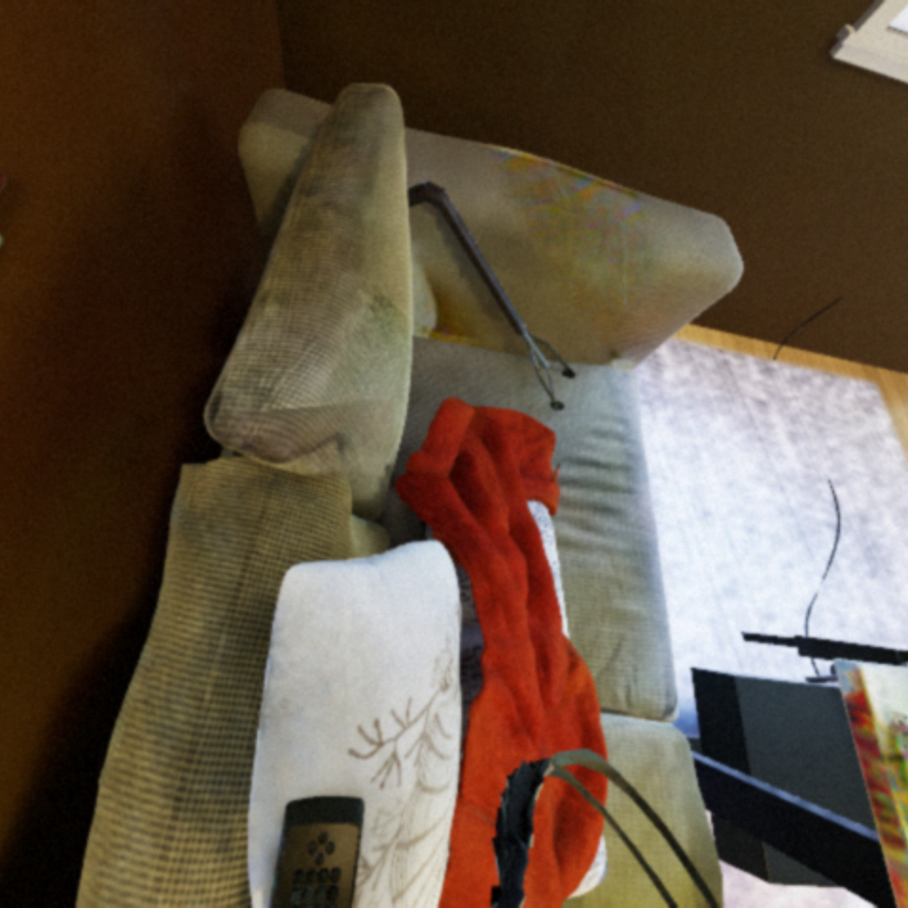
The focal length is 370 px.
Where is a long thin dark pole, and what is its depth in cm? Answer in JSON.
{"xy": [428, 188], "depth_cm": 61.3}
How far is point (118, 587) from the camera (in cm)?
71.1
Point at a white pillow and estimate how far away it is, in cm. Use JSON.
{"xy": [345, 663], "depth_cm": 26.2}
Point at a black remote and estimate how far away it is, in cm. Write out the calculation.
Position in the image: (322, 871)
Opposite edges: (278, 847), (359, 857)
Size in pixels = √((359 − 278)² + (857 − 847)²) = 82 px
Real size ≈ 5.3 cm
Depth = focal length × real size ÷ size in pixels = 370 × 5.3 ÷ 82 = 23.9 cm
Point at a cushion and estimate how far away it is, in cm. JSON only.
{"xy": [349, 356], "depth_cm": 39.4}
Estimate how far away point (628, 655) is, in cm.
74.7
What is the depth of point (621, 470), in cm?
88.4
